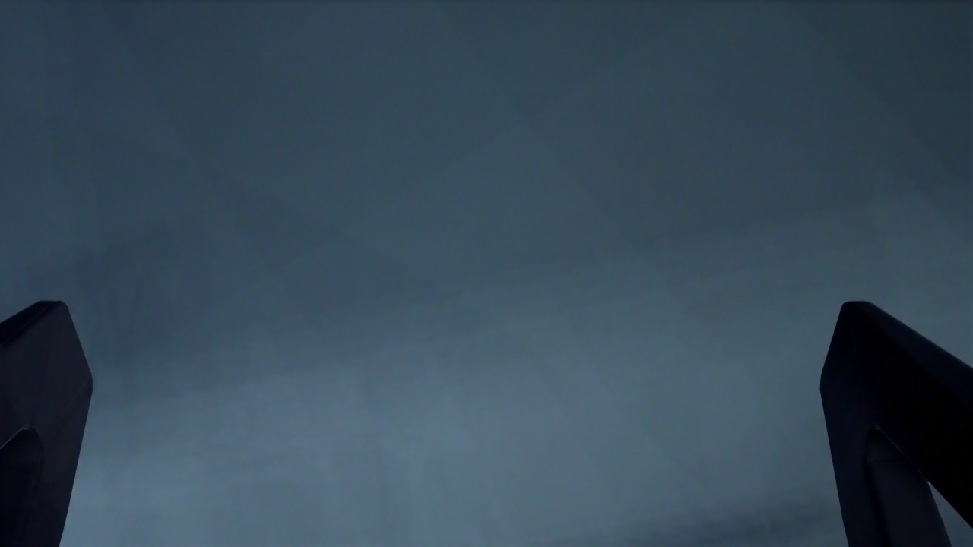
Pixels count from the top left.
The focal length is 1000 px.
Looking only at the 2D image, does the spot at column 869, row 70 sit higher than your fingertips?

yes

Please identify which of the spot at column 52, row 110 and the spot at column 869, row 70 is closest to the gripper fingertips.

the spot at column 869, row 70

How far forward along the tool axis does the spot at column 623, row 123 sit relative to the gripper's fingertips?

~22.1 centimeters

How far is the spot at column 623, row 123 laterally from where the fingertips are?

right by 5.2 centimeters

